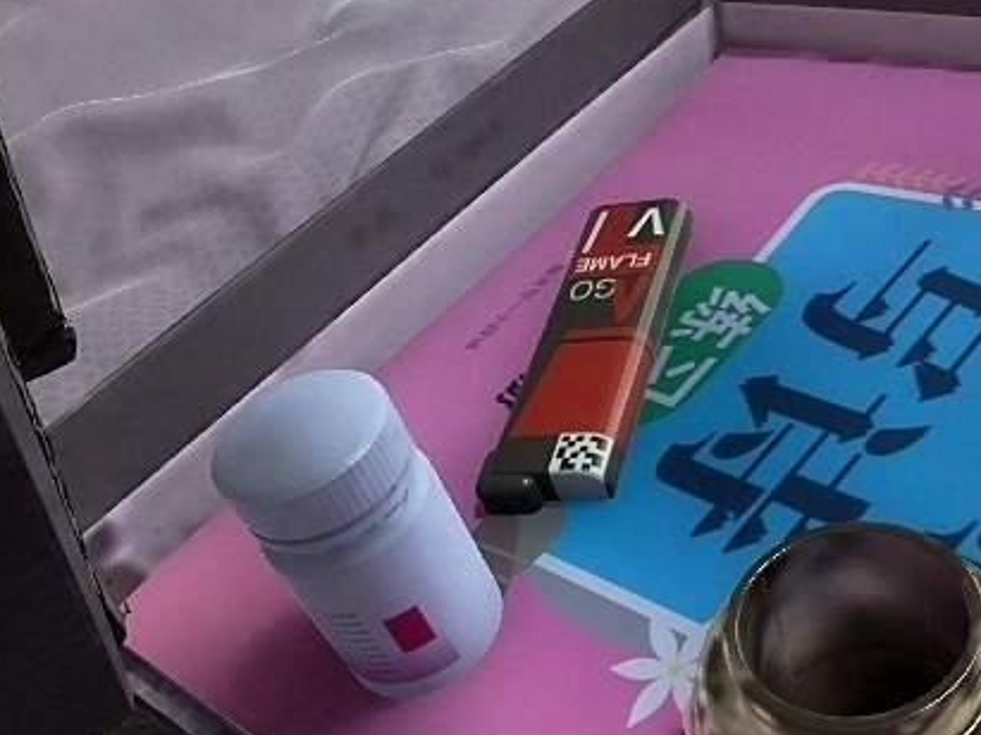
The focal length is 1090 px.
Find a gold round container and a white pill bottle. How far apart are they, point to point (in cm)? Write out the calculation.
Gold round container: pixel (901, 657), depth ≈ 13.9 cm
White pill bottle: pixel (385, 600), depth ≈ 15.2 cm
Gap across the image ≈ 6.9 cm
Depth gap = 15.2 - 13.9 = 1.3 cm
Total distance = sqrt(gap across the image^2 + depth gap^2) = sqrt(6.9^2 + 1.3^2) = 7.0 cm
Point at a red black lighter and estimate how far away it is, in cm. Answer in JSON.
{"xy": [545, 433], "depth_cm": 18.9}
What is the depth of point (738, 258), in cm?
22.5
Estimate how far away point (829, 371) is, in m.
0.193
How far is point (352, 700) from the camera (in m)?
0.172
